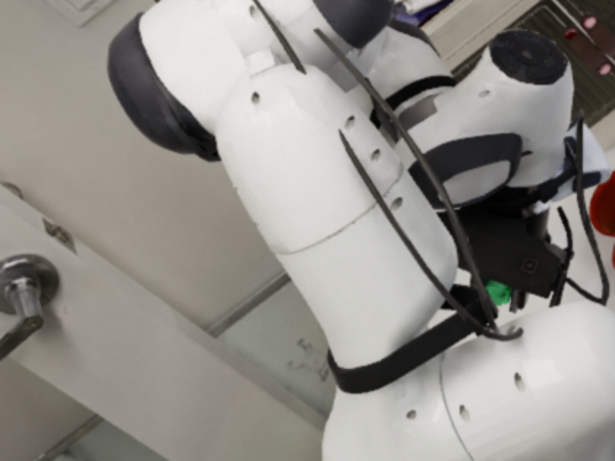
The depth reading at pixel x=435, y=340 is 5 feet.
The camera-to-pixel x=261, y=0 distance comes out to 5 feet.
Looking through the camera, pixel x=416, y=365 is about 5 feet away.
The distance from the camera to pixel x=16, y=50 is 9 feet.
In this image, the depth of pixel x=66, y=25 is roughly 9 feet.
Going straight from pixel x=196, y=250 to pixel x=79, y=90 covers 1 foot.
